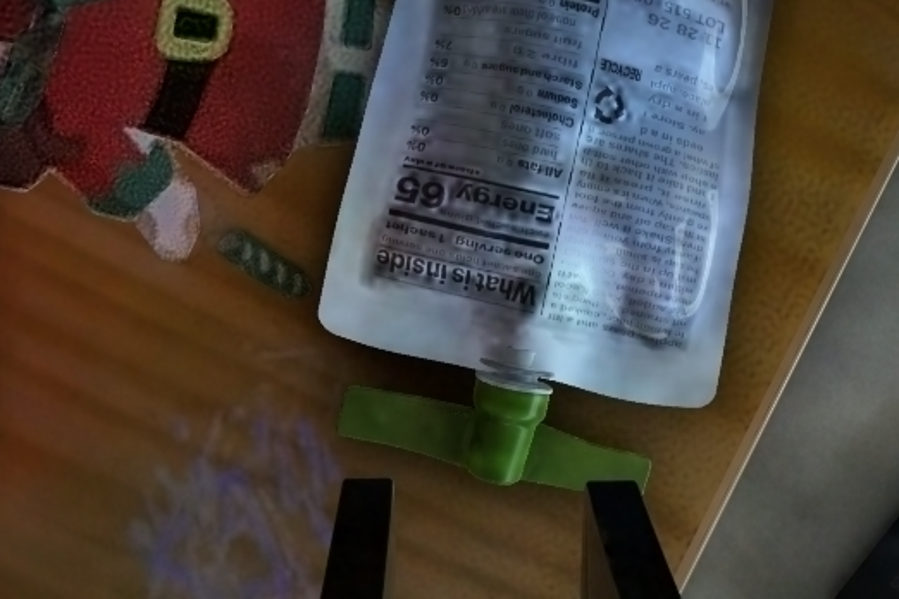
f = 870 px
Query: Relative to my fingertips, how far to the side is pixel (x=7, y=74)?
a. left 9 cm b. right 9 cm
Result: a
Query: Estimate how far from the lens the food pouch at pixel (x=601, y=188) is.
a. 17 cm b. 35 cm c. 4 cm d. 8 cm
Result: a
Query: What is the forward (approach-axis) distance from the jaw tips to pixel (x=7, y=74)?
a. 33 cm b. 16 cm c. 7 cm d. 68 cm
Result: c
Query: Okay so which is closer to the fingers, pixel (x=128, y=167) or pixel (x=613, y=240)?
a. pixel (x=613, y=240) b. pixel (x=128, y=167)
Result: a
